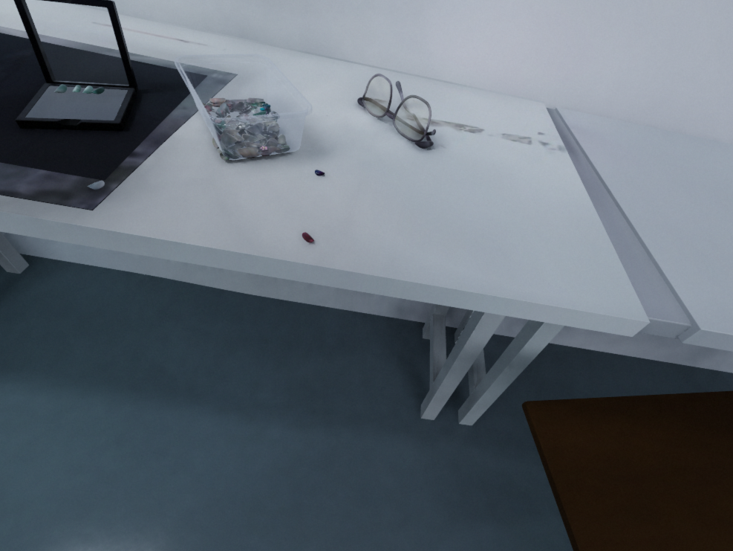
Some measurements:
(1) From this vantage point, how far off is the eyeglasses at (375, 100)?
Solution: 51.6cm
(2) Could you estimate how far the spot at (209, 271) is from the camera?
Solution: 115.5cm
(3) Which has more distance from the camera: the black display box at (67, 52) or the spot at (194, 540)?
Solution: The spot at (194, 540)
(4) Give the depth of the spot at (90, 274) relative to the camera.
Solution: 120.1cm
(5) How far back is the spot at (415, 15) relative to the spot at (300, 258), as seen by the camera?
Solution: 27.7cm
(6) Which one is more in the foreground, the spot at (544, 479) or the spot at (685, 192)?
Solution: The spot at (685, 192)
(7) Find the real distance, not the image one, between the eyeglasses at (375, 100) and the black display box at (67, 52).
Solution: 36.3cm
